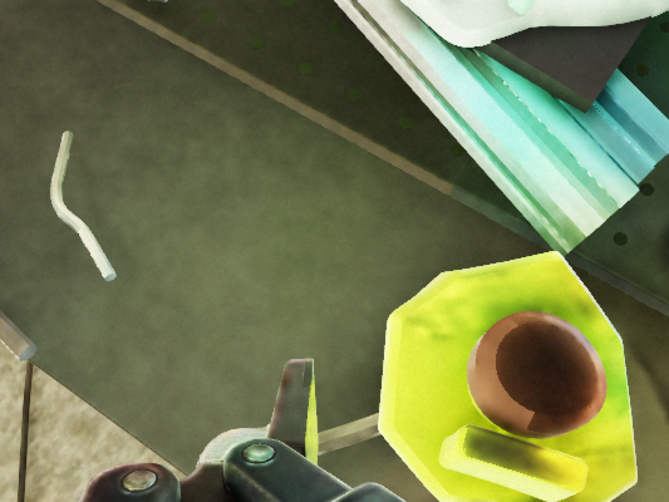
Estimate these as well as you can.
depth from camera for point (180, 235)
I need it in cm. 29cm
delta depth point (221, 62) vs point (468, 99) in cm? 4cm
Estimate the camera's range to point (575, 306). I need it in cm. 20cm
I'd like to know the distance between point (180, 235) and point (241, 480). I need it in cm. 20cm
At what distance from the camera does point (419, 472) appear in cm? 21cm
